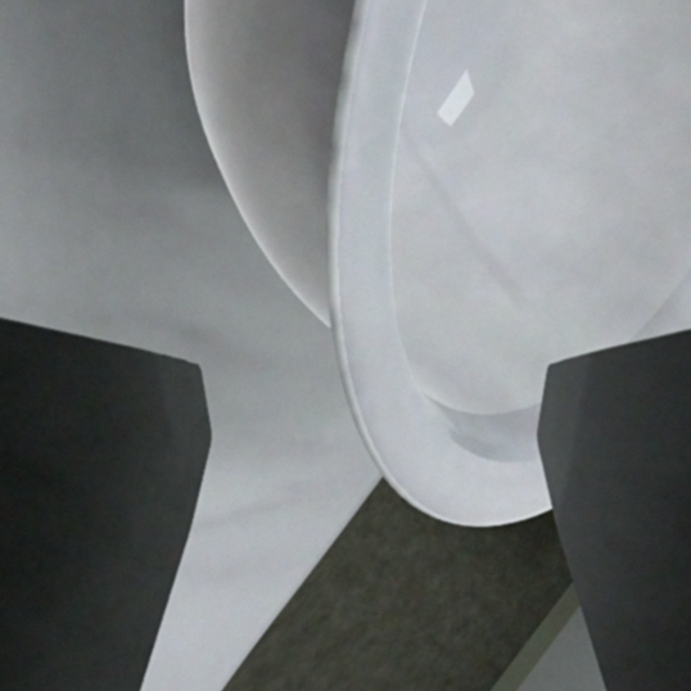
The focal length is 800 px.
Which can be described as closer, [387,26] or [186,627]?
[387,26]

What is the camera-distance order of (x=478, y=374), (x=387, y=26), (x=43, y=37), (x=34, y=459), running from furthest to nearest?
(x=478, y=374) → (x=43, y=37) → (x=387, y=26) → (x=34, y=459)

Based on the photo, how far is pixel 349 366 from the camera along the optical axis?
12.5 cm

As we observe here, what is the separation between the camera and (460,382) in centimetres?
21.7

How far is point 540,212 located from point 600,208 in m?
0.020

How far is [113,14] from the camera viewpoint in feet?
0.681

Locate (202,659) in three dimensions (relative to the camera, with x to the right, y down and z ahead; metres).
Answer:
(-0.064, 0.142, 0.370)

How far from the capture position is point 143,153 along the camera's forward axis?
0.232 meters

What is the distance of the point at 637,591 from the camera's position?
62mm

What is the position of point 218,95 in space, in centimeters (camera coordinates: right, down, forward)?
(-2.5, -5.0, 16.1)

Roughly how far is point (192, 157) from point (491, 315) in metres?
0.105

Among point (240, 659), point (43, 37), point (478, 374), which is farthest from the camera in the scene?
point (240, 659)

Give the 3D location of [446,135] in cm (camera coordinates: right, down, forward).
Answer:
(3.6, -7.5, 28.4)

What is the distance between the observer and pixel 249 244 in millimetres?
274

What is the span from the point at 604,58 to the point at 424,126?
0.215ft

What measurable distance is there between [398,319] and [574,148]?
0.319ft

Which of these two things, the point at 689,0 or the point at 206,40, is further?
the point at 689,0

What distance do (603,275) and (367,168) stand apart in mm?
172

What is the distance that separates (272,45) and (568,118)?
0.169m

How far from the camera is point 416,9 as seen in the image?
0.338ft

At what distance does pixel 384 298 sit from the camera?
12.6 cm

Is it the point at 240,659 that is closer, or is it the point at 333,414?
the point at 333,414

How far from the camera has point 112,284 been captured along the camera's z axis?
246 mm
